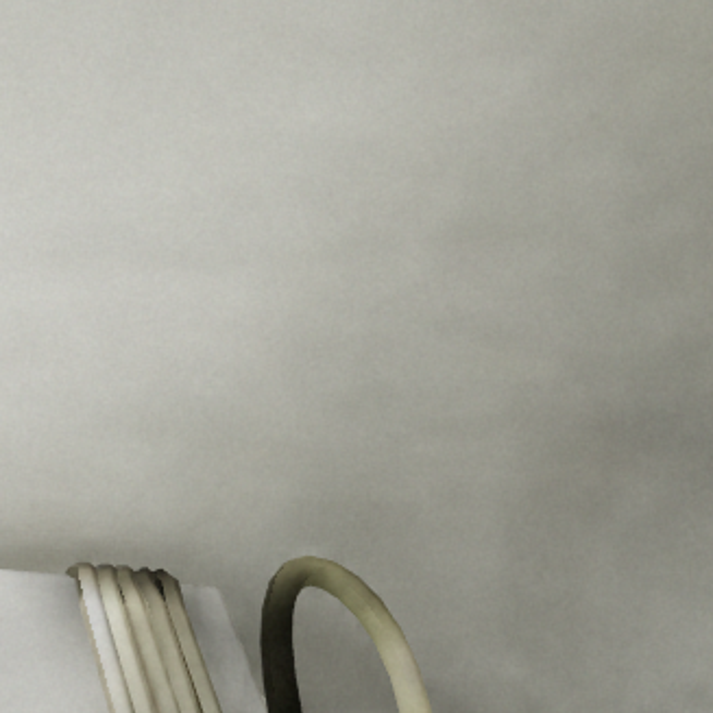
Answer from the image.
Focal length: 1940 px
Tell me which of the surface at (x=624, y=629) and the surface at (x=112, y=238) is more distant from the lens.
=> The surface at (x=624, y=629)
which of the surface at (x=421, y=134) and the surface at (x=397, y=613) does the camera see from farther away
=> The surface at (x=397, y=613)
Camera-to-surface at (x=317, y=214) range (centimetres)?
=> 19.2 cm
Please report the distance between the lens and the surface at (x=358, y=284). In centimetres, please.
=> 20.0 cm
